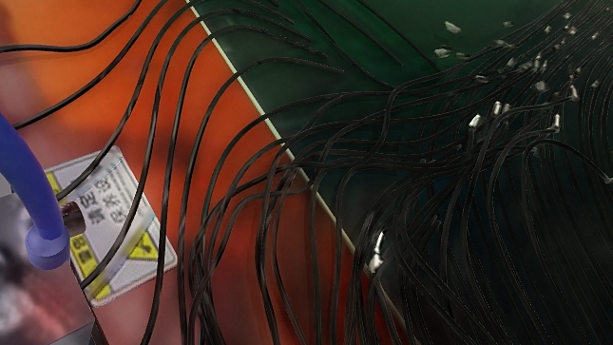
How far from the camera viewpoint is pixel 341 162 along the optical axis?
12.73 inches

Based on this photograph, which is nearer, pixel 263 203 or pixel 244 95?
pixel 263 203

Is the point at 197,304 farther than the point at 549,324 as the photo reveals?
No

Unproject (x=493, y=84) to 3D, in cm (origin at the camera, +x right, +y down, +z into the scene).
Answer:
(17.1, -8.2, 44.9)

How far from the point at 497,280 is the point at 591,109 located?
24.9 cm

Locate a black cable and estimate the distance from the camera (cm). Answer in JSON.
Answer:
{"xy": [226, 152], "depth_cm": 29.0}

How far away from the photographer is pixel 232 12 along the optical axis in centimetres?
35.5

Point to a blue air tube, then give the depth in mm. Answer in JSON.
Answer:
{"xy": [11, 159], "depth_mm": 64}

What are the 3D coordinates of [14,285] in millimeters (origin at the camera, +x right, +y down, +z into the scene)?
(-65, 25, 98)

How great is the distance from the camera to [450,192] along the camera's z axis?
0.344 m

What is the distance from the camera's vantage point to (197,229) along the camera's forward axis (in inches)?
10.38

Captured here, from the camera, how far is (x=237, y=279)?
0.855 feet

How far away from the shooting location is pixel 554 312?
13.50 inches

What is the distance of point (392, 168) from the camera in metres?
0.338

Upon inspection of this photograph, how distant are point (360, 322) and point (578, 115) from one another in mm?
339

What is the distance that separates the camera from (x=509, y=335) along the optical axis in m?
0.317

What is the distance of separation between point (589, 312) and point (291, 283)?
0.227m

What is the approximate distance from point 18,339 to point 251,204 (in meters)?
0.195

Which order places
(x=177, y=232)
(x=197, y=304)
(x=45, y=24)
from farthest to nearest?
(x=45, y=24) → (x=177, y=232) → (x=197, y=304)
